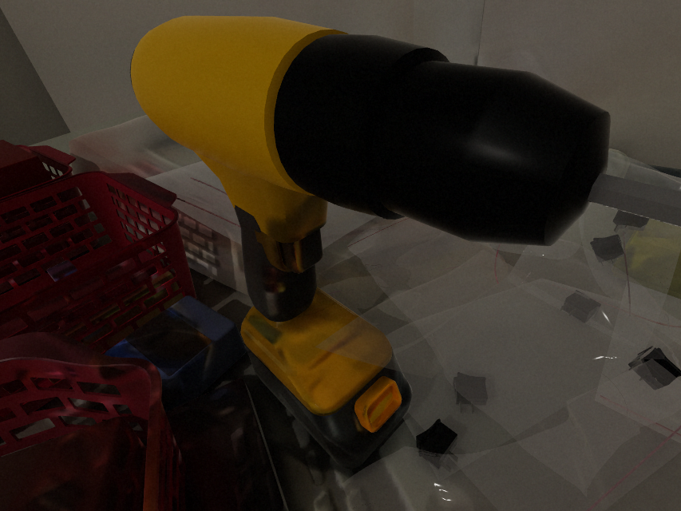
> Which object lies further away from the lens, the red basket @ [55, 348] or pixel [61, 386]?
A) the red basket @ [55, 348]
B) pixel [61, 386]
B
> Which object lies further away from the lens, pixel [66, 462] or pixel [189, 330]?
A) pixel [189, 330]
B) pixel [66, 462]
A
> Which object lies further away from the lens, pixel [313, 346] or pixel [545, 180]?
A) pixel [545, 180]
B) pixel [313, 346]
B
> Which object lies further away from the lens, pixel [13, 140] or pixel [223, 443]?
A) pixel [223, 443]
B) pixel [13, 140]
B
